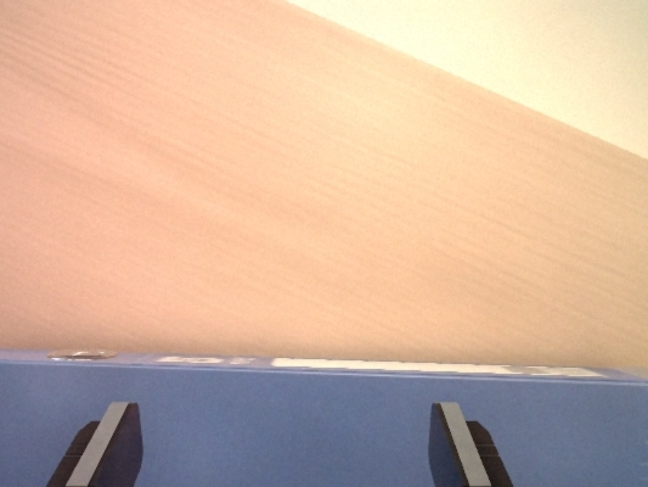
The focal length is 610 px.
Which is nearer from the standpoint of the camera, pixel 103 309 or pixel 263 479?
pixel 263 479

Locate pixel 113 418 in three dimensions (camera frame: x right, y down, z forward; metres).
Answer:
(-0.057, 0.048, 0.164)

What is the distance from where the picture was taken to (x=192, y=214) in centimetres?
28.3

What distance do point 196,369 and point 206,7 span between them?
170 mm

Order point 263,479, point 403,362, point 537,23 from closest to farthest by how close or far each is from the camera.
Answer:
1. point 263,479
2. point 403,362
3. point 537,23

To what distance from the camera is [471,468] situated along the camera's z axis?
0.483 ft

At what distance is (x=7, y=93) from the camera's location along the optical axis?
0.286 m

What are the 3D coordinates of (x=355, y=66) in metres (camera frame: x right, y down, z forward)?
(0.015, -0.084, 0.289)

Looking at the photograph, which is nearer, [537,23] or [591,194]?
[591,194]

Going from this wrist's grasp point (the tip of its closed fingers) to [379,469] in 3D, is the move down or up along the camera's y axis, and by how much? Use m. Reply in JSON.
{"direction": "down", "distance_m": 0.036}

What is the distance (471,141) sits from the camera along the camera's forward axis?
0.287 m

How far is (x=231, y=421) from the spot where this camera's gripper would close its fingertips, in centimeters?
6.4

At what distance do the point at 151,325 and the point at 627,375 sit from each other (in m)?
0.210

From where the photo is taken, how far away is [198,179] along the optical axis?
284mm

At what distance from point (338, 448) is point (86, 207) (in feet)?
0.520

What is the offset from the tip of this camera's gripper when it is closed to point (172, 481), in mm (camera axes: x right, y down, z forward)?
(-49, 41, 54)

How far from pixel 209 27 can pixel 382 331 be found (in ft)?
0.543

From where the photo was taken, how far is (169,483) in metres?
0.239

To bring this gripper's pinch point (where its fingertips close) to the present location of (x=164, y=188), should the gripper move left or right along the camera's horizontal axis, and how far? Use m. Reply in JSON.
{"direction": "left", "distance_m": 0.063}

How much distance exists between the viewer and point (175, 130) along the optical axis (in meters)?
0.286

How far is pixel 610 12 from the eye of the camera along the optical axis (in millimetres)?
449

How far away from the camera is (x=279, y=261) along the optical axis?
0.283m

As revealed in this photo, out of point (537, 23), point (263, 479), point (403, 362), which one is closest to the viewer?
point (263, 479)

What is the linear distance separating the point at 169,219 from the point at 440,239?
12.7 cm

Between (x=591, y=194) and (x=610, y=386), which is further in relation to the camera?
(x=591, y=194)

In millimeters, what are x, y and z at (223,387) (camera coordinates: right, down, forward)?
(-40, 57, 241)

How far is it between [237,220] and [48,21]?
0.435ft
